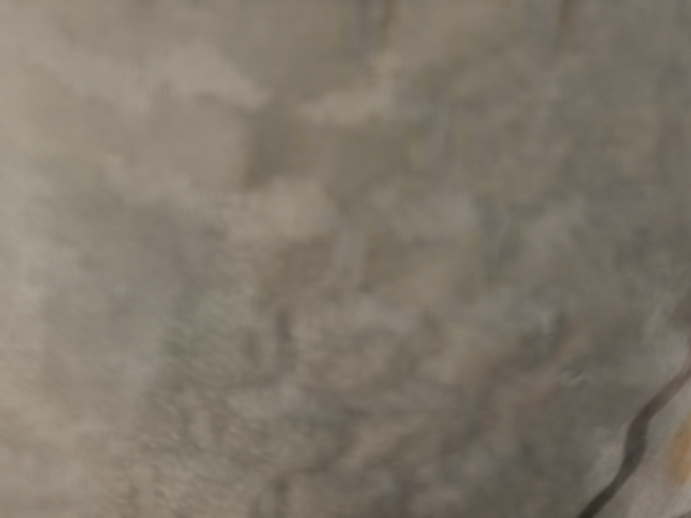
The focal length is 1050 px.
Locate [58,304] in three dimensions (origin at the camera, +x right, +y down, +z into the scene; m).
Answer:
(-0.014, 0.002, 0.049)

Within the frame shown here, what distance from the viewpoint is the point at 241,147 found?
0.042 m

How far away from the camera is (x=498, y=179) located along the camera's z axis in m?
0.044

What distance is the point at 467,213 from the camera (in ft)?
0.146

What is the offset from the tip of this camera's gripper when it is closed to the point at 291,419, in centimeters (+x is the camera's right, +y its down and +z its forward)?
(0.1, -1.4, -7.6)

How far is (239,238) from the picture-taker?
45 mm

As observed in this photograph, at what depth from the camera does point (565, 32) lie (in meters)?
0.040

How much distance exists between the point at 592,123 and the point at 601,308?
0.43 inches

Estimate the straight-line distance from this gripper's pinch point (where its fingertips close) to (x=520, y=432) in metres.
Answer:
0.075

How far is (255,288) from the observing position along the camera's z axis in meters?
0.046

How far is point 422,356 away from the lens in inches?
1.94

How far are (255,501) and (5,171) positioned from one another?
0.070 feet

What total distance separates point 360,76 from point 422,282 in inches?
0.41

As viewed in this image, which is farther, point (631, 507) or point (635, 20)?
point (631, 507)

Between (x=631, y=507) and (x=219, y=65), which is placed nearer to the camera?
(x=219, y=65)

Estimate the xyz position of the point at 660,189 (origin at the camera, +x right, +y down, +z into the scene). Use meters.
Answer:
(0.014, -0.003, 0.046)

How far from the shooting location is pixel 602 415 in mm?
55

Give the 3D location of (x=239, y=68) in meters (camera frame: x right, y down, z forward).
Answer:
(-0.004, -0.007, 0.040)

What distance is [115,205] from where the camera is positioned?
45 mm
